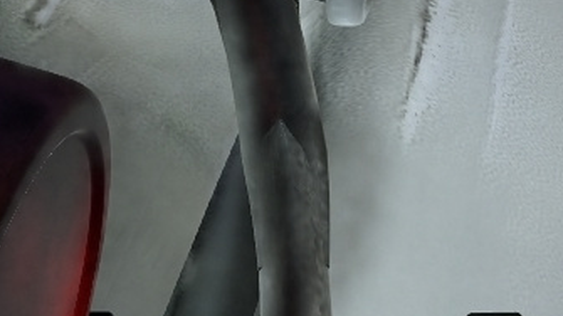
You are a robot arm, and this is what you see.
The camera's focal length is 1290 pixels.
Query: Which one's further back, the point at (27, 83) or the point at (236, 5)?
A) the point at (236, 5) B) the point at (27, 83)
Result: A
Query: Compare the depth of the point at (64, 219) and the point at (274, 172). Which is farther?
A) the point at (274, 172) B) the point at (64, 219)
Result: A
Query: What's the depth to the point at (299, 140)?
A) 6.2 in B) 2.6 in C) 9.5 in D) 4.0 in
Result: A
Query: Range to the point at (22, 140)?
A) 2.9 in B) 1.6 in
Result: A
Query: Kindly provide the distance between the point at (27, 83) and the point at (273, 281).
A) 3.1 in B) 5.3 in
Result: A
